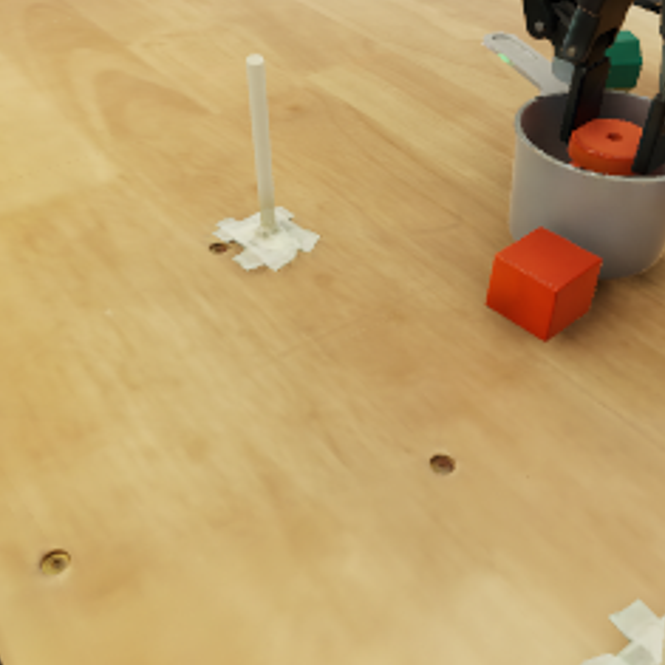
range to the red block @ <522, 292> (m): 0.336
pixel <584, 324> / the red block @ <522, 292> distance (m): 0.036
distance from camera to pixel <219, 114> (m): 0.490
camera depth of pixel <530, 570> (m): 0.259
